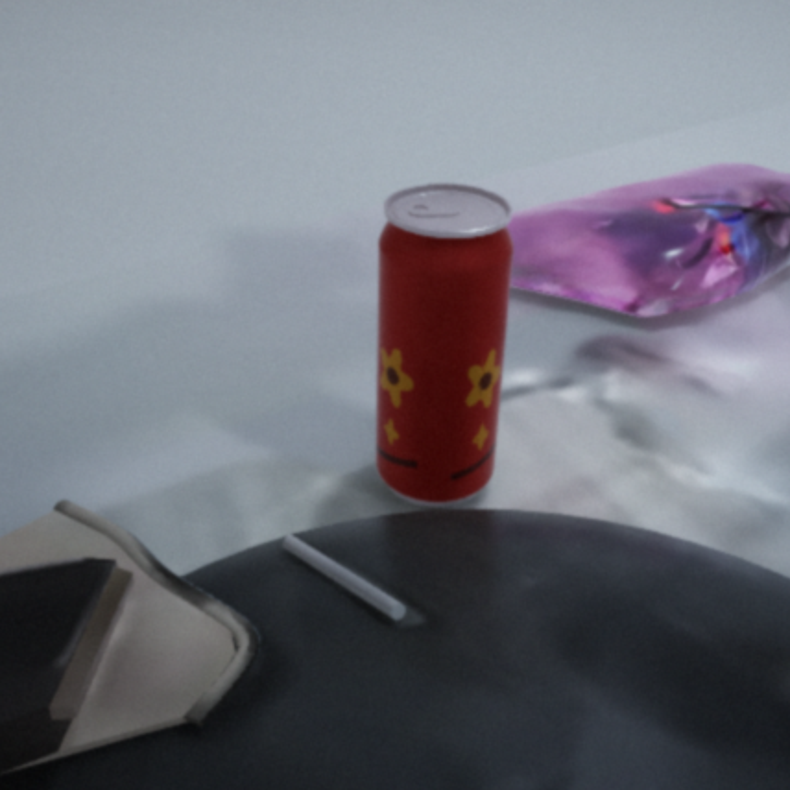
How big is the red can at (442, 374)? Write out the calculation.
Real span ~ 14.8 cm
Endpoints: (440, 507), (447, 183)
Span in pixels = sqrt((447 - 440)**2 + (507 - 183)**2) = 324 px
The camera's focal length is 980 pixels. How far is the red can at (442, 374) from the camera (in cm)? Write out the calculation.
Distance from the camera = focal length * real span / span in pixels = 980 * 14.8 / 324 = 44.8 cm
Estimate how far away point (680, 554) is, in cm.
40.8
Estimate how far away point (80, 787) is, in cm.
29.4
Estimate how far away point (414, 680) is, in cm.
31.6
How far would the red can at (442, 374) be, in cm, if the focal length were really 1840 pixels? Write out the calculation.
Distance from the camera = focal length * real span / span in pixels = 1840 * 14.8 / 324 = 84.0 cm
